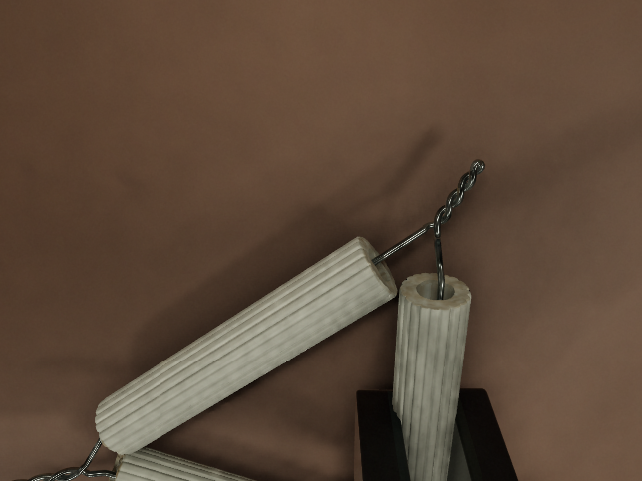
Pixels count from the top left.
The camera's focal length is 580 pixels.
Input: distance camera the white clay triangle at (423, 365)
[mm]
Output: 87 mm
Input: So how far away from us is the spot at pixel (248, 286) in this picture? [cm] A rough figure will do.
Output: 10 cm
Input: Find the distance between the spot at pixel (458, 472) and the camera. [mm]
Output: 92 mm
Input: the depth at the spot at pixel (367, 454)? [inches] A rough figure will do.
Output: 3 in
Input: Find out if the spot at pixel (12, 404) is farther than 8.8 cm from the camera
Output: yes
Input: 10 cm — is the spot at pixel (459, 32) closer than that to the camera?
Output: yes
